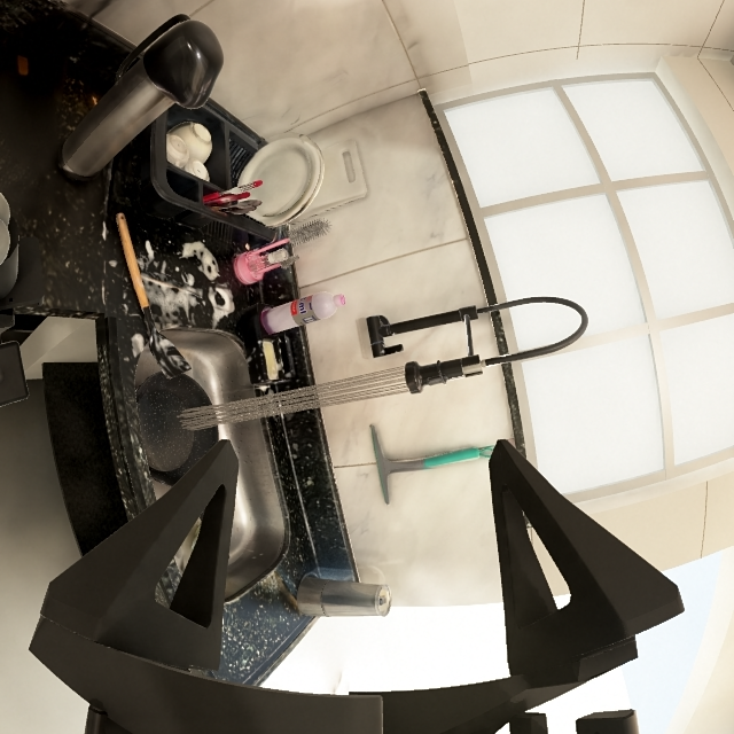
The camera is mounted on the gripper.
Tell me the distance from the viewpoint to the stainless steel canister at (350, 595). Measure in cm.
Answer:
78.2 cm
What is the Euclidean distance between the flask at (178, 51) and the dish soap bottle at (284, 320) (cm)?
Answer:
64.4 cm
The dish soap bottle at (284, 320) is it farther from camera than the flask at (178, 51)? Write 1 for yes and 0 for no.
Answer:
1
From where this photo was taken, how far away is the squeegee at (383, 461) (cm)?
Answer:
88.4 cm
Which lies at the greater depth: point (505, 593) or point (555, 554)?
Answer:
Point (505, 593)
